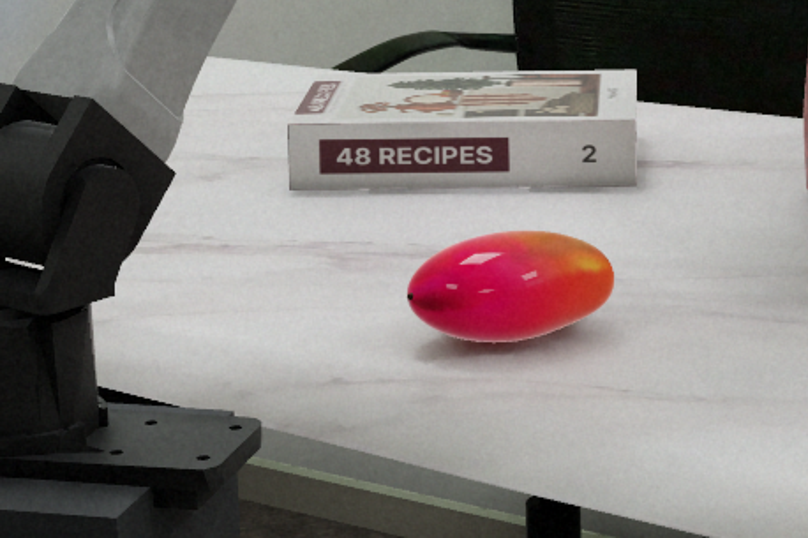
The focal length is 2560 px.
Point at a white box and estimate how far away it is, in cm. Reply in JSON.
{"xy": [463, 113], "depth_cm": 159.6}
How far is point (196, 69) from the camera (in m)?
1.154
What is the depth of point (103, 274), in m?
1.107
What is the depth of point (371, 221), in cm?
151.7
